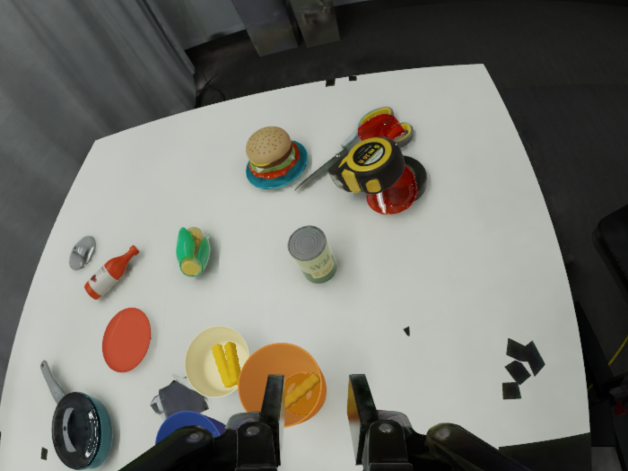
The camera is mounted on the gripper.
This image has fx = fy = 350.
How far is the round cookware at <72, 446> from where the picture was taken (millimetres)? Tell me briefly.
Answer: Estimated at 331 millimeters.
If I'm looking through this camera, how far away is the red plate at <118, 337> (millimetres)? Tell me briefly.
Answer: About 442 millimeters.
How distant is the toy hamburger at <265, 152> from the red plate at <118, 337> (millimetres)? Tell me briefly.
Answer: About 340 millimeters apart.
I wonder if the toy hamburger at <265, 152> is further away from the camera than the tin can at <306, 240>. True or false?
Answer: true
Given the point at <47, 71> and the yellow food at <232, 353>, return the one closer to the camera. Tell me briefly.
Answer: The yellow food at <232, 353>, it seems.
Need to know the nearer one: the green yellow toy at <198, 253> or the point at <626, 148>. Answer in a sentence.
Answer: Pretty sure it's the green yellow toy at <198, 253>.
